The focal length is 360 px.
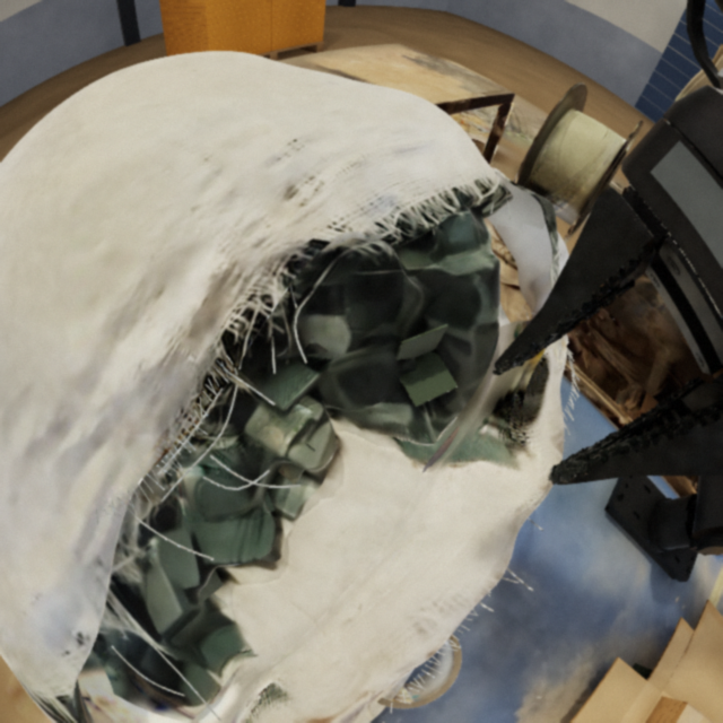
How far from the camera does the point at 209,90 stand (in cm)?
26.1

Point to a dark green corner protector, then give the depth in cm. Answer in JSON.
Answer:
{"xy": [426, 385], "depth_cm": 31.3}

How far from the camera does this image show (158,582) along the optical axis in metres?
0.221

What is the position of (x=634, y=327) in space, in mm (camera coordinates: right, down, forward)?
(1030, -130, 1099)

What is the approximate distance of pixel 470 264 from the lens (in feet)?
1.045

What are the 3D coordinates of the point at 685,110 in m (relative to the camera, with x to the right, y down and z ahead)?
(0.041, -0.032, 0.024)

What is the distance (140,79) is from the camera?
0.269 m

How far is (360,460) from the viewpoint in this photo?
13.19 inches

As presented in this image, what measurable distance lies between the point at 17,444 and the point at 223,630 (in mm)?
236

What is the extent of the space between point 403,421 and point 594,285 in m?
0.244

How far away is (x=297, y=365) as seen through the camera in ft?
1.028

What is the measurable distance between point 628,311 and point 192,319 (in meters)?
1.455

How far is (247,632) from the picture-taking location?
0.818ft

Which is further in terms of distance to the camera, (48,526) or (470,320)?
(470,320)

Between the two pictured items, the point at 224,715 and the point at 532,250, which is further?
the point at 532,250

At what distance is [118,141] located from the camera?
0.694 feet

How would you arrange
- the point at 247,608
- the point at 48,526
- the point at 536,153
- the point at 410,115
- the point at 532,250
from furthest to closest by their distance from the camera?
the point at 536,153 > the point at 532,250 > the point at 410,115 > the point at 247,608 > the point at 48,526

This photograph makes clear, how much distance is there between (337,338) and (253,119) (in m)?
0.196
